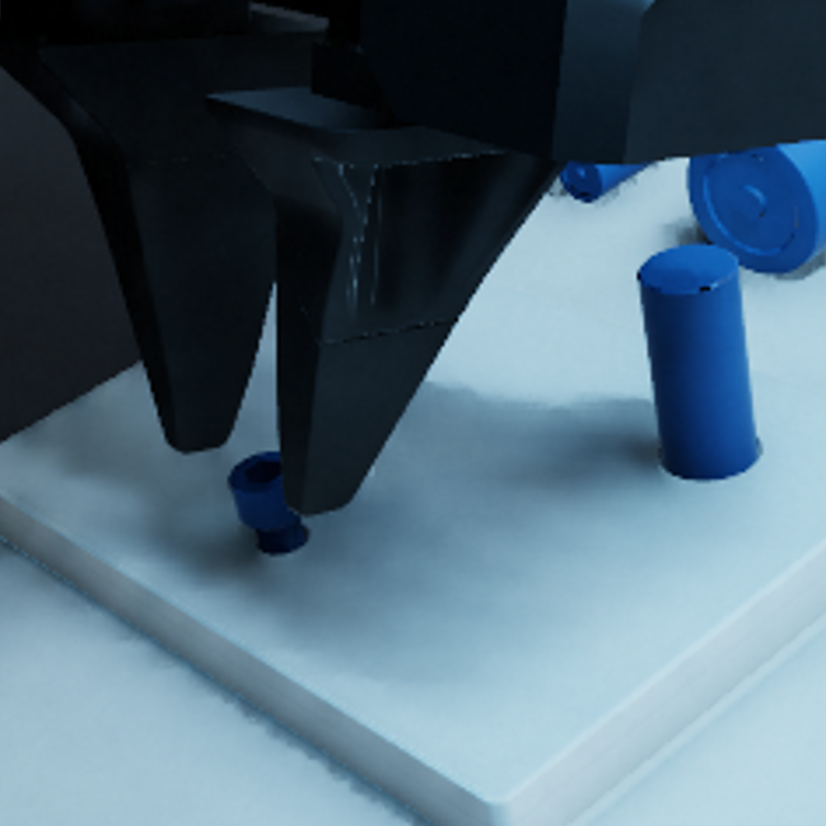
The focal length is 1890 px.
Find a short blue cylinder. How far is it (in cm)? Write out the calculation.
Pixel: (708, 397)
Opposite edges: (684, 245), (716, 479)
Size in the image = sqrt((716 - 684)^2 + (479 - 245)^2) = 236 px
Real size ≈ 3.9 cm
Distance = focal length * real size / size in the image = 1890 * 3.9 / 236 = 31.2 cm
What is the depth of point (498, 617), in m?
0.29
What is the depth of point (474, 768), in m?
0.27
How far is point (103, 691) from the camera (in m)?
0.32
